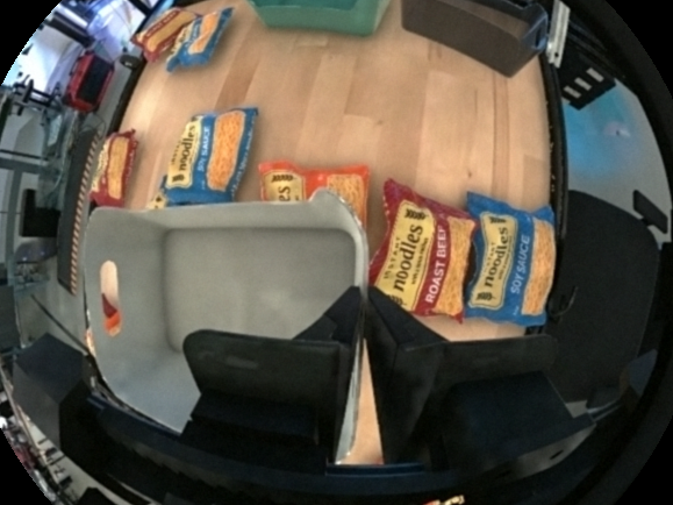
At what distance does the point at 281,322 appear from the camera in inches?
7.27

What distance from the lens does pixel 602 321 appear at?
1.280ft

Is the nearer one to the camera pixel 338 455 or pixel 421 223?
pixel 338 455

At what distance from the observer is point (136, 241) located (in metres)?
0.171

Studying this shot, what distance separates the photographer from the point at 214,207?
0.135m

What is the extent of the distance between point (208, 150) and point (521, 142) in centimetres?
39.0

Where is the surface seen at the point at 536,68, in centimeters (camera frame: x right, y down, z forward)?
(31.0, -28.7, 24.0)

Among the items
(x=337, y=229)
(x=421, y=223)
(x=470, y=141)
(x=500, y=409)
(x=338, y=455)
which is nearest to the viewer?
(x=500, y=409)

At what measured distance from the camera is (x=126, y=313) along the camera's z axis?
0.159 metres

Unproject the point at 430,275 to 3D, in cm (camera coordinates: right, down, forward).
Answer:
(8.8, 2.1, 23.0)

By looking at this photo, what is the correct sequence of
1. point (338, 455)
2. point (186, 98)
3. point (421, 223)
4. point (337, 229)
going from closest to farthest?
point (338, 455)
point (337, 229)
point (421, 223)
point (186, 98)

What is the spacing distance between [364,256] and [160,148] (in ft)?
1.284

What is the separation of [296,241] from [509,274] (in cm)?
22.3

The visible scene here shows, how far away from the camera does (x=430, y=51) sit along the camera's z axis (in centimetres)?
26.2

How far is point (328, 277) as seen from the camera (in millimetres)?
179

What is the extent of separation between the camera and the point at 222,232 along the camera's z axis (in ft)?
0.627

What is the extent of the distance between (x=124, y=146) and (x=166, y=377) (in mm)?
356

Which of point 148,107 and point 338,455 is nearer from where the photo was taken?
point 338,455

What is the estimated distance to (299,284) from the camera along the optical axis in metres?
0.182

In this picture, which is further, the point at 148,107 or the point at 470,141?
the point at 148,107

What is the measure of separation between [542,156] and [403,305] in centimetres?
27.4

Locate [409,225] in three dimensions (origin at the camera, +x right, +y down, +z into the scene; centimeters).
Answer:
(6.7, -2.5, 22.8)

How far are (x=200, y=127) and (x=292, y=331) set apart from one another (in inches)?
10.41
